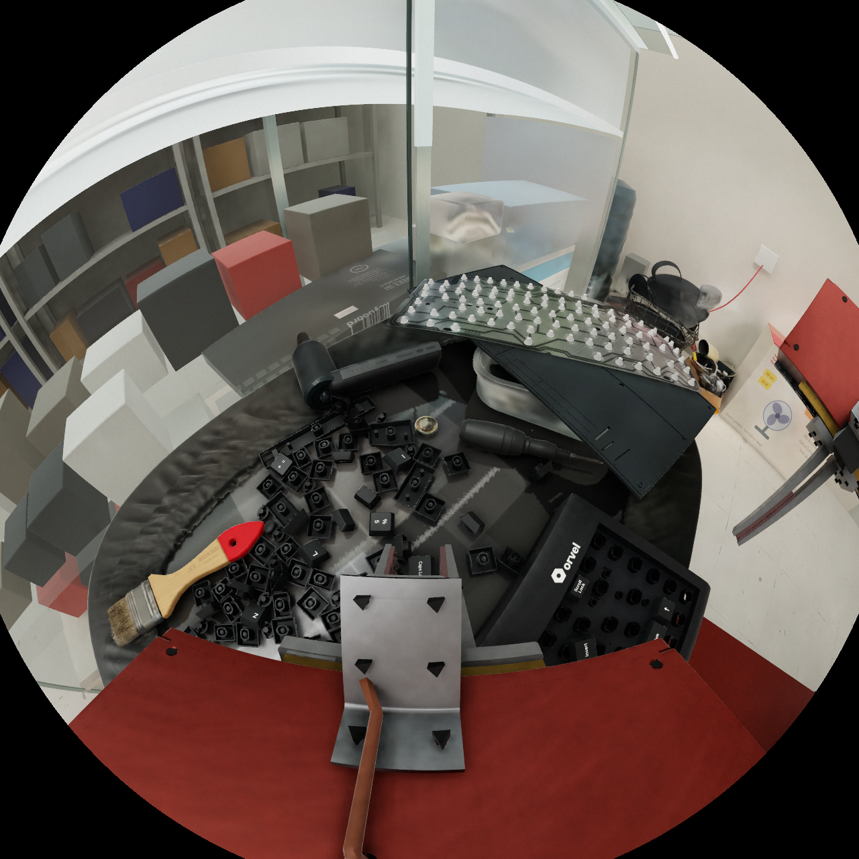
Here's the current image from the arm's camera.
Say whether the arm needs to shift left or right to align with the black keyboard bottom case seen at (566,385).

That's right.

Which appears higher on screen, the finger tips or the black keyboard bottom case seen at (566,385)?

The black keyboard bottom case seen at (566,385) is higher in the picture.

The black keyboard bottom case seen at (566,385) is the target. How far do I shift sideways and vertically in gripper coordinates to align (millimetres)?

Move the gripper 116 mm right and 104 mm up.

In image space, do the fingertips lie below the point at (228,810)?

No.

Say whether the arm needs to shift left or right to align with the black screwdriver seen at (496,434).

That's right.

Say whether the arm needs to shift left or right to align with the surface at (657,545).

That's right.

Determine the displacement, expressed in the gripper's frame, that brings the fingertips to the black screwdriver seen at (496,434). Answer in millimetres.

The hand-frame displacement from the fingertips to the black screwdriver seen at (496,434) is 59 mm right, 65 mm up and 75 mm forward.

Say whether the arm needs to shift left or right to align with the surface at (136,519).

That's left.

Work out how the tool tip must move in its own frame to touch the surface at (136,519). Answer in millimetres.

In the gripper's own frame, the offset from the fingertips to the surface at (136,519) is 270 mm left, 12 mm down and 28 mm forward.

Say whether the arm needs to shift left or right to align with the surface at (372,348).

That's left.

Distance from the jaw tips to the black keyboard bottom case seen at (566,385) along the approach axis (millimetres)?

74 mm more.

